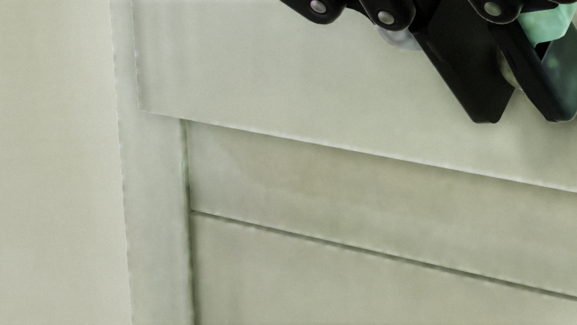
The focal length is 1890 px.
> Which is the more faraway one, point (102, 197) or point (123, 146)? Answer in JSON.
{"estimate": "point (102, 197)"}
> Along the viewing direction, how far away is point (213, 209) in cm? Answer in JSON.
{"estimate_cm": 61.1}
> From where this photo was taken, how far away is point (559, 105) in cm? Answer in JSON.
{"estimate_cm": 46.9}
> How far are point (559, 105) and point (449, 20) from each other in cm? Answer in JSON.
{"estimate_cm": 3.5}
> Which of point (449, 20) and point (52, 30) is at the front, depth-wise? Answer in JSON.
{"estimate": "point (449, 20)"}
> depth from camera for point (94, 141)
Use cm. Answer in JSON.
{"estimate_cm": 107.1}
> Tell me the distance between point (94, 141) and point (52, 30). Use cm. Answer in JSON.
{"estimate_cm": 6.7}
